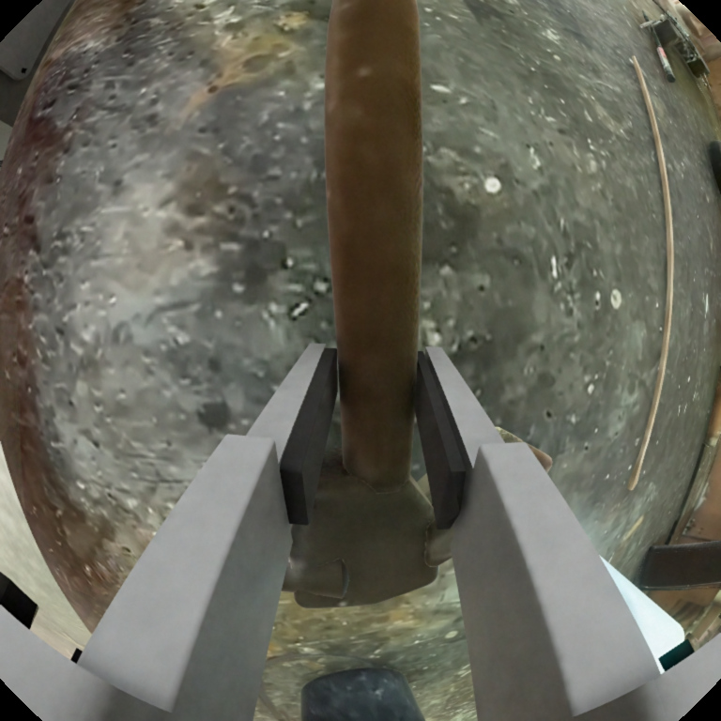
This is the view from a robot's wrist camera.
<question>Is the thin pale wooden stick within a radius of 100 mm around the gripper fingertips? Answer yes or no.</question>
<answer>no</answer>
